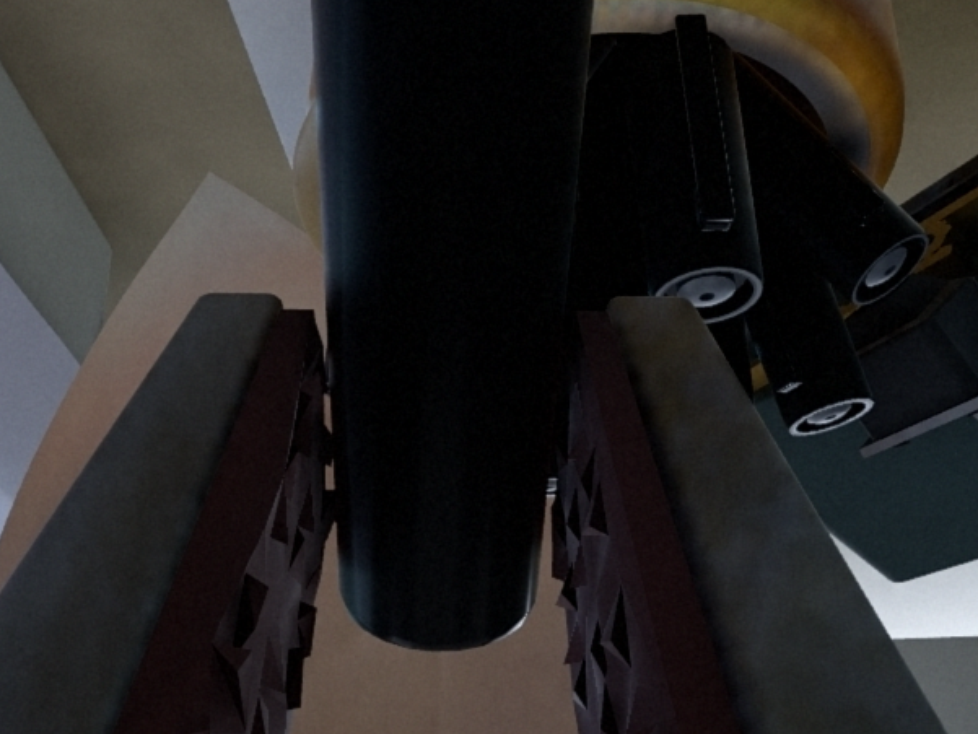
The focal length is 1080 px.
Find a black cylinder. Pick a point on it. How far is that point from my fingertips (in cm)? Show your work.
Where the fingertips would meet: at (443, 424), depth ~ 7.2 cm
Black cylinder: at (479, 33), depth ~ 5.1 cm
Ahead = object depth - fingertip depth = 5.1 - 7.2 = -2.1 cm
Right of the fingertips ~ 0.2 cm
Down from the fingertips ~ -1.7 cm
Straight-line distance = sqrt(ahead**2 + right**2 + down**2) = sqrt((-2.1)**2 + 0.2**2 + (-1.7)**2) = 2.7 cm
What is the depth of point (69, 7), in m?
1.234
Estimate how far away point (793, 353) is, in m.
0.171
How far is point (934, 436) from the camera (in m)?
0.246
